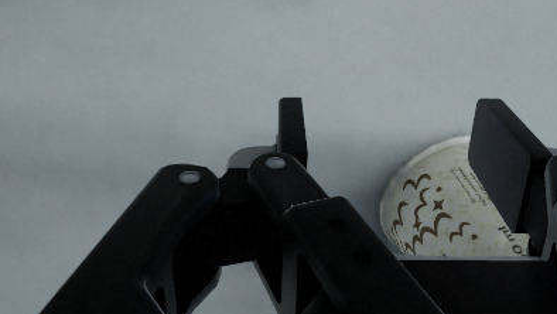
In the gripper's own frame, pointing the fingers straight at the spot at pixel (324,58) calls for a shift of 1.0 cm to the left and 1.5 cm down.
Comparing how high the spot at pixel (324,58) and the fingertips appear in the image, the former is higher.
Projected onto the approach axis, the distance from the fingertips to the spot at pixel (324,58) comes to 10.2 cm.
